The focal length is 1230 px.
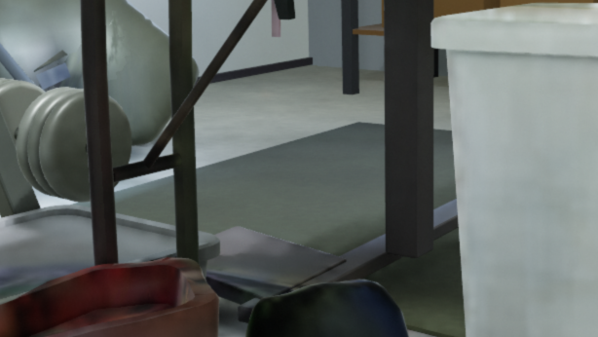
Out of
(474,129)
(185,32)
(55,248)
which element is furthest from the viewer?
(55,248)

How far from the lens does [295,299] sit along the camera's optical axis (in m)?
1.646

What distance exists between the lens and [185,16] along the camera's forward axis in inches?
65.29

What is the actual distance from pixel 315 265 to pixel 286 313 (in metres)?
0.662

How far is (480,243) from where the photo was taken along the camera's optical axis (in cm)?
152.0

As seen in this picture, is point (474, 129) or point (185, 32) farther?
point (185, 32)

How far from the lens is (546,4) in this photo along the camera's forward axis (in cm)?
163.0

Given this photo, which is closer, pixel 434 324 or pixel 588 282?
pixel 588 282

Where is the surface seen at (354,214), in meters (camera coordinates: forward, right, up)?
(3.047, 0.136, -0.114)

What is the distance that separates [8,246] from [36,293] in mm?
402

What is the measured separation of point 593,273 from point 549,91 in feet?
0.716

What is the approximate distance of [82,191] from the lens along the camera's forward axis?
1.938m

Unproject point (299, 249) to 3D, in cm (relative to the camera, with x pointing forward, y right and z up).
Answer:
(238.2, 0.1, -15.7)

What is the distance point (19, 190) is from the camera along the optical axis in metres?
2.054

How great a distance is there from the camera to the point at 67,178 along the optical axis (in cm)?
191.3

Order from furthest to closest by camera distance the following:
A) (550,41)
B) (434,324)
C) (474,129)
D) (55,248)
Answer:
1. (434,324)
2. (55,248)
3. (474,129)
4. (550,41)

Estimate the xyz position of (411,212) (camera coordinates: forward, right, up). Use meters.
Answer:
(2.329, 0.211, -0.083)

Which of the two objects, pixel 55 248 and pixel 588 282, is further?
pixel 55 248

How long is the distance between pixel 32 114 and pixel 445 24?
75.4 cm

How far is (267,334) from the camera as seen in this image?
5.246 feet

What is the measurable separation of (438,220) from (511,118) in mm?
1141

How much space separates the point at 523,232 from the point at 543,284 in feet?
0.220

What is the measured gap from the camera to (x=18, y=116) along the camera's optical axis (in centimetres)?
205.6
